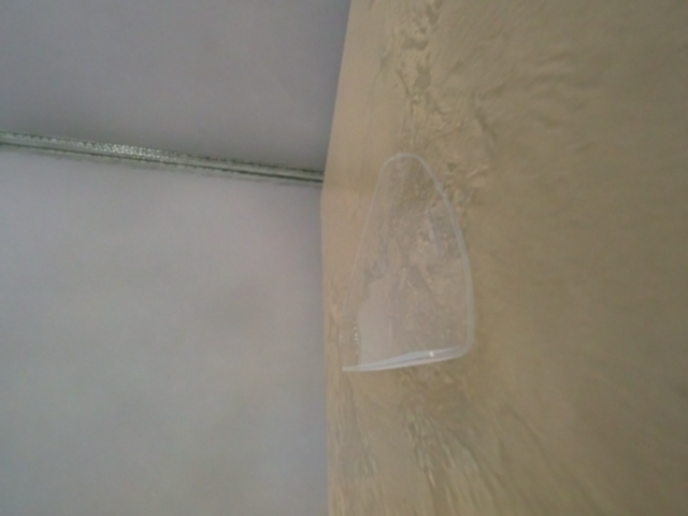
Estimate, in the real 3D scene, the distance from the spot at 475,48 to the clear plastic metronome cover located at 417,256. approx. 74mm
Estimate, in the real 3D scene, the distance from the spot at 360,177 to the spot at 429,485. approx. 209mm
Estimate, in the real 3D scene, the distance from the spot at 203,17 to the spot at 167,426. approx. 573mm
